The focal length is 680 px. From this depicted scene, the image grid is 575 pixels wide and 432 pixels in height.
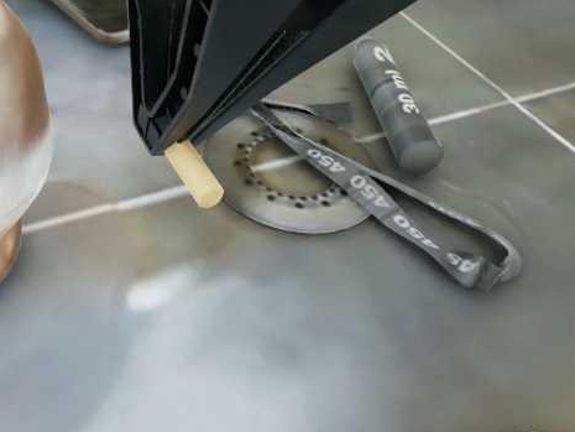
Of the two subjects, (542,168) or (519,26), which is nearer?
(542,168)

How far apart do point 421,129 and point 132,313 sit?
0.626ft

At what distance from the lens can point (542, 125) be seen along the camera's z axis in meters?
0.457

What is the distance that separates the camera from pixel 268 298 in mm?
306

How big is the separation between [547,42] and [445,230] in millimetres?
264

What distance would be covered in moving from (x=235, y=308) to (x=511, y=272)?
0.463 feet

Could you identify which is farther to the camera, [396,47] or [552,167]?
[396,47]

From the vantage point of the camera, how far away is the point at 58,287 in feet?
0.933

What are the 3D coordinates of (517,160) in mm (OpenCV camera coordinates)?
(139, -34, 423)

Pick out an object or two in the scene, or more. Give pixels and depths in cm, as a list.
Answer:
- pale yellow cylinder (195, 167): 16.7 cm
- grey strap (386, 209): 35.6 cm

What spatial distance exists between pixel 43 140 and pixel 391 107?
0.219 meters

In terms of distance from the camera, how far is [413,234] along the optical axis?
1.141ft

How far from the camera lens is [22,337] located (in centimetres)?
26.5

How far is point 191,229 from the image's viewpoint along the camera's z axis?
324mm

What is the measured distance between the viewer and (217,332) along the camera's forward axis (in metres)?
0.287

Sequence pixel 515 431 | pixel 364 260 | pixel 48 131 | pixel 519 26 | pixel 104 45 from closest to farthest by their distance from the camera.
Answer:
pixel 48 131
pixel 515 431
pixel 364 260
pixel 104 45
pixel 519 26

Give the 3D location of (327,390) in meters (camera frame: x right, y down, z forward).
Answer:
(0.015, 0.070, 0.279)

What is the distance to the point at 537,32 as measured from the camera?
55.7cm
